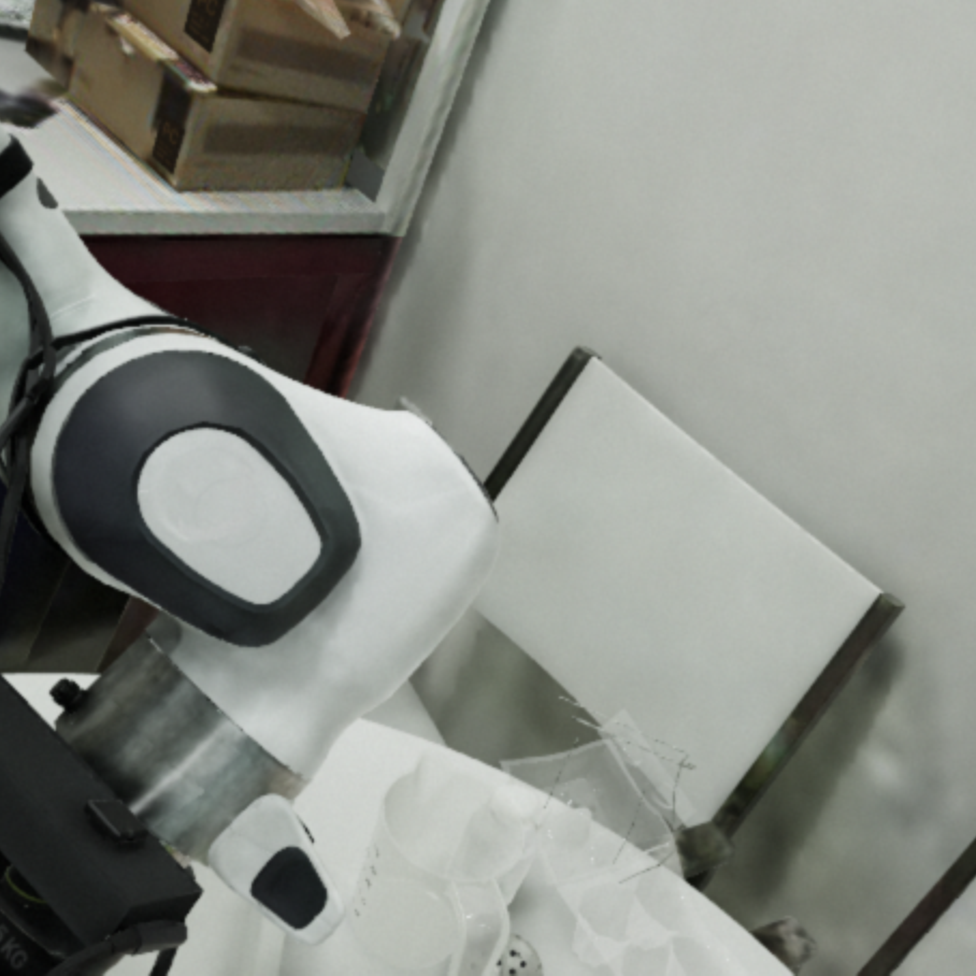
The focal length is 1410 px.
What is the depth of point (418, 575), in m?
0.54
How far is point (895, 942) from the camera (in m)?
1.24
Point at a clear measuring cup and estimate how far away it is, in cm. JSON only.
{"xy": [458, 901], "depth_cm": 72.4}
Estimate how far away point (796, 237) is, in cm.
140.8
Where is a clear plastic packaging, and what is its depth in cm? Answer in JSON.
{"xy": [587, 854], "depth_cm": 89.2}
